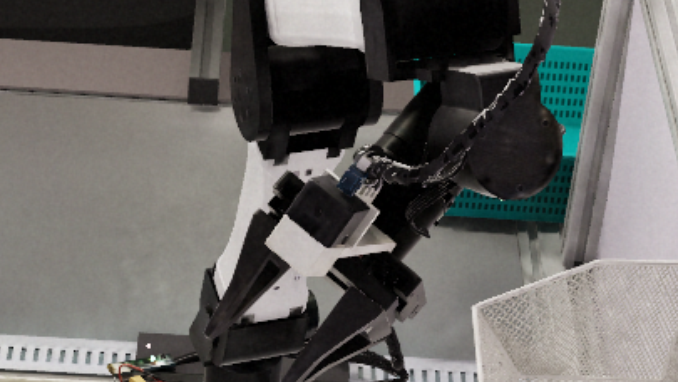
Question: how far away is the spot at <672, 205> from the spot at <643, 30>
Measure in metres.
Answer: 0.20

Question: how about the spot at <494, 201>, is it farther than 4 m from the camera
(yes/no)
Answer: No.

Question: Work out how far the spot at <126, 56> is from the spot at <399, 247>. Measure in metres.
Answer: 1.02

